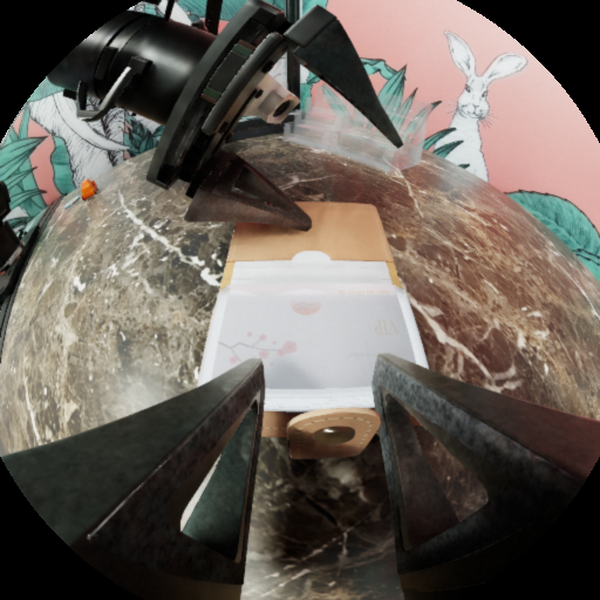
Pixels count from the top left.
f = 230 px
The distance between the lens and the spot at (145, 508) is 0.012 m.
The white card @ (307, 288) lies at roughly 0.115 m from the camera.
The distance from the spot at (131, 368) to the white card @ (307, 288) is 0.103 m.
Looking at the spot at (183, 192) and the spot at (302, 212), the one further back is the spot at (183, 192).
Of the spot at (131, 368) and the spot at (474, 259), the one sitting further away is the spot at (474, 259).
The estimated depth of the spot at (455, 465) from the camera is 0.068 m.
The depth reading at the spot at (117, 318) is 0.116 m.
